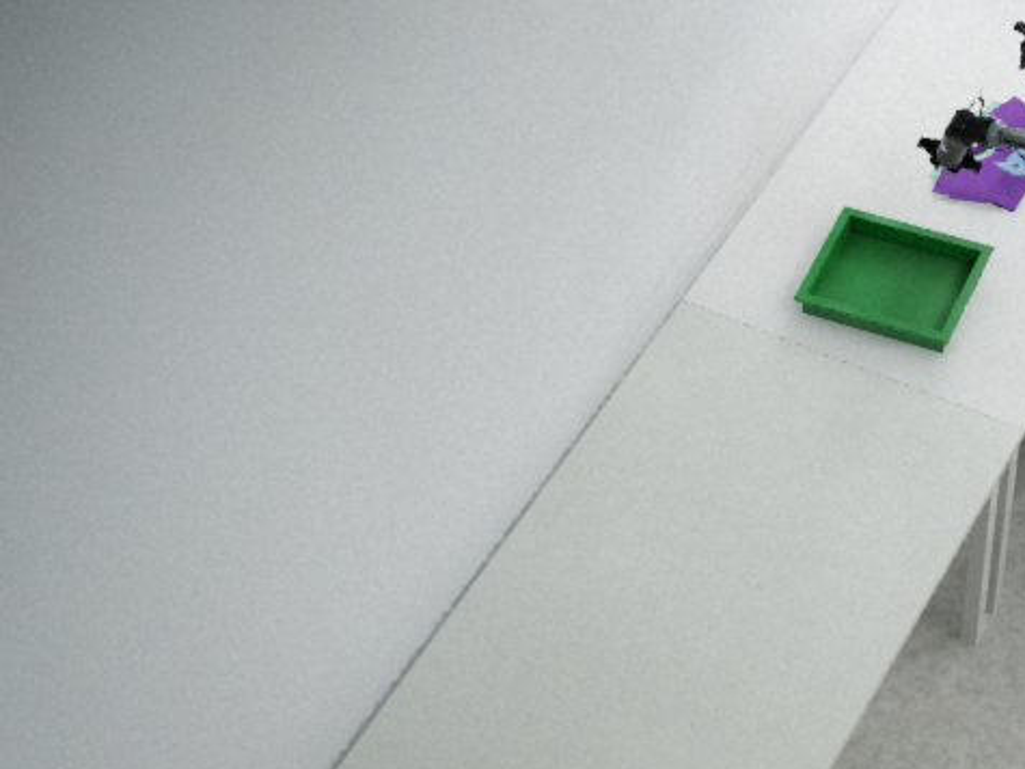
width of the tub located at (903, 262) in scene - 1.1 ft
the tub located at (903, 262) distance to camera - 14.1 ft
